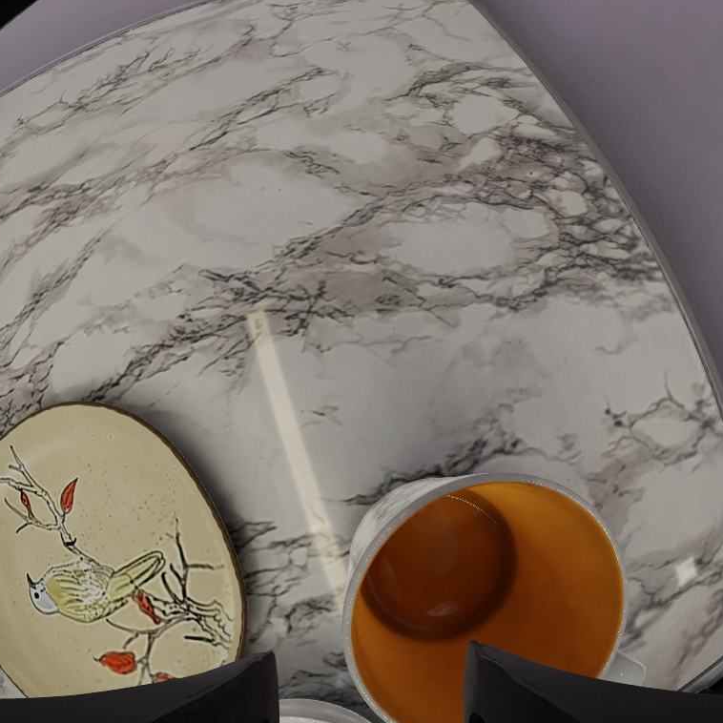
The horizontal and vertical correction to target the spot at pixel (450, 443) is 4.6 centimetres to the right and 2.9 centimetres up.
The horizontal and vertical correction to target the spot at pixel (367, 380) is 0.2 centimetres to the right and 6.3 centimetres up.
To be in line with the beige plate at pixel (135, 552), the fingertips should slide 12.5 centimetres to the left.
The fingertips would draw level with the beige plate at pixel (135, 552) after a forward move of 14.5 centimetres.
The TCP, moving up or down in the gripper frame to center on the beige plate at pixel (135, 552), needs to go 3.3 centimetres down.
